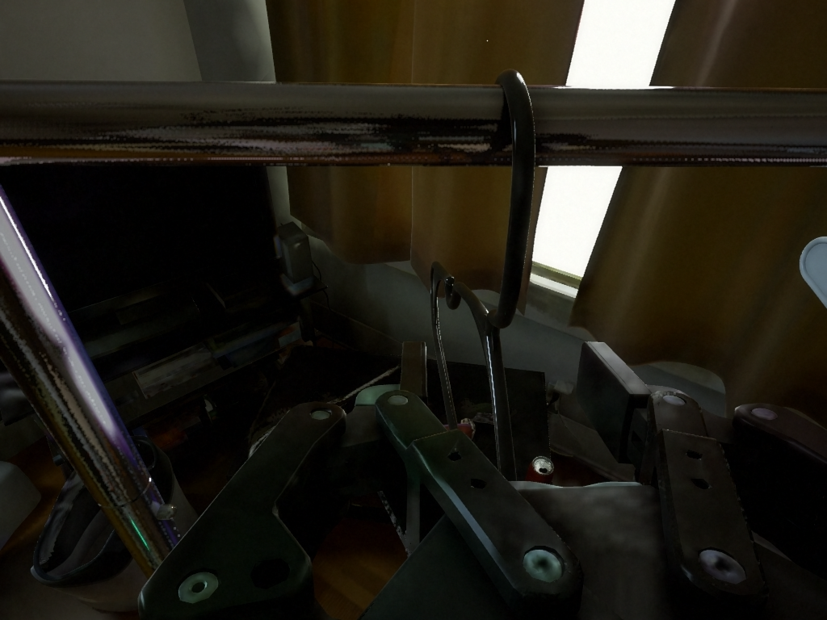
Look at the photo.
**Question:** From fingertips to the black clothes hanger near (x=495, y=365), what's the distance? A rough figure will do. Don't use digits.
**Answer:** Two centimetres.

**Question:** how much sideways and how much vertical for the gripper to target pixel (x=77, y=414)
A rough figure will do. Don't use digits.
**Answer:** Seventeen centimetres to the left / four centimetres down.

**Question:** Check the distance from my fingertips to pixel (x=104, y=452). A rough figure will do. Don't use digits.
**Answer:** Nineteen centimetres.

